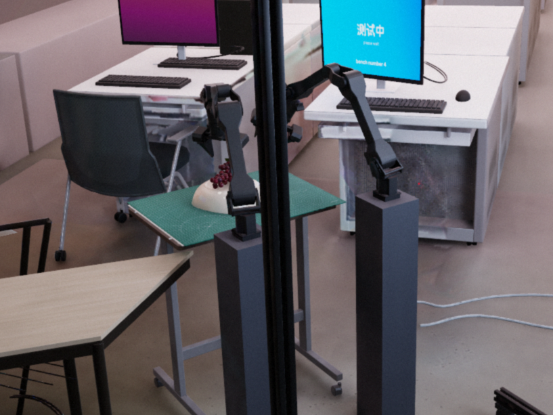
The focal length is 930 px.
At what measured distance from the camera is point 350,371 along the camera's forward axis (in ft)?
11.387

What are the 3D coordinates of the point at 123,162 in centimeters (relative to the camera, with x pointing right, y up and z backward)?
(-69.8, 20.7, -422.9)

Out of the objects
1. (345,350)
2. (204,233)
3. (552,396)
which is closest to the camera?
(204,233)

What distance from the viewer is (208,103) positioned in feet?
9.727

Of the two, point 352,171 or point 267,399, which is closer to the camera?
point 267,399

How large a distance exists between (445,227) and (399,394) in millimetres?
1495

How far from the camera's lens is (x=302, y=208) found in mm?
3045

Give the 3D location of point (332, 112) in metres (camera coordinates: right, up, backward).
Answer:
(0.238, 0.404, -3.922)

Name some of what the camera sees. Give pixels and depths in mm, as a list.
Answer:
- chair [107,122]: 4152 mm

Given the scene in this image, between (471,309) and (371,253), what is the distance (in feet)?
3.785

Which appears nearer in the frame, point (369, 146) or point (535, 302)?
point (369, 146)

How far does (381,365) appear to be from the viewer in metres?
2.987

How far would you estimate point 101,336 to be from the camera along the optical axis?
2388 millimetres

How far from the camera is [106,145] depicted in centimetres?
420.8

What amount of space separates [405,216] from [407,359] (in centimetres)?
51.1

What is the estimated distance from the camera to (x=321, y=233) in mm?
4681

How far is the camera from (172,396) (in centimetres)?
336.1

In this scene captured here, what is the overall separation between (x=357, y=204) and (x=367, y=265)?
0.641 feet
